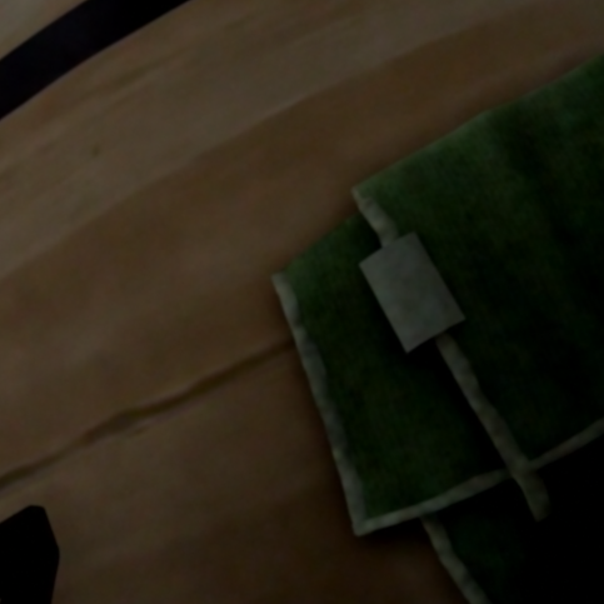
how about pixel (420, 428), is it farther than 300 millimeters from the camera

No.

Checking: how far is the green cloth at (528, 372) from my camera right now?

115 millimeters.

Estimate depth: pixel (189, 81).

177 millimeters.

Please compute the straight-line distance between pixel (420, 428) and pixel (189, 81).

127 millimeters.

